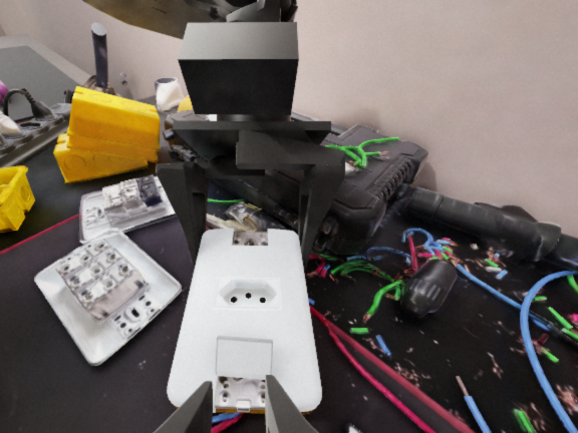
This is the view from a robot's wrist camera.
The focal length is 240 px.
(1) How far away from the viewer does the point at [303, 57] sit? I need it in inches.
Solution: Somewhere near 13.6 inches.
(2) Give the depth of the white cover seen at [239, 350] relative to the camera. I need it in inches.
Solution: Depth: 4.5 inches.
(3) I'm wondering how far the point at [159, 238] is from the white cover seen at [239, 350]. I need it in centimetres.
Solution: It's about 17.4 centimetres.
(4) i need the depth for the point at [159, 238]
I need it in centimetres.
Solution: It's roughly 23.6 centimetres from the lens.
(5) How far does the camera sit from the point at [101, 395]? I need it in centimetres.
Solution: 14.0 centimetres.
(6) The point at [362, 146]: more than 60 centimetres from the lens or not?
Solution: No.
